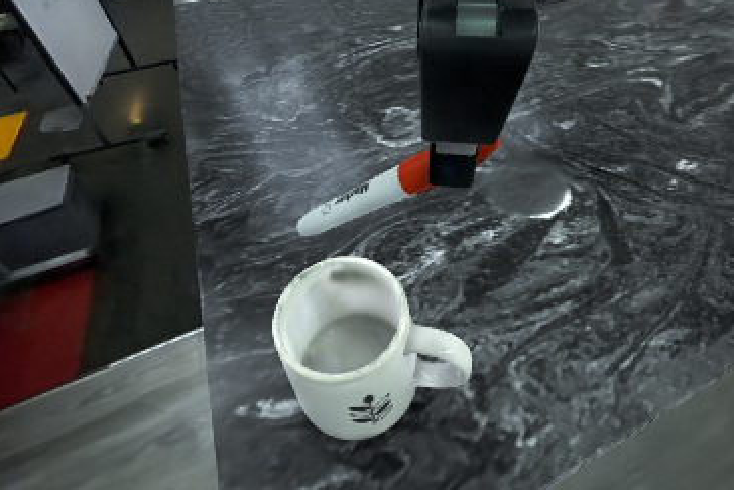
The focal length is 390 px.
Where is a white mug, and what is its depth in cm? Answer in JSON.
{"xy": [347, 394], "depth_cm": 23.1}
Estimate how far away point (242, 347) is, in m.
0.348
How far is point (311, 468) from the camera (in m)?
0.280
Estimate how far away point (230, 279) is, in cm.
40.3
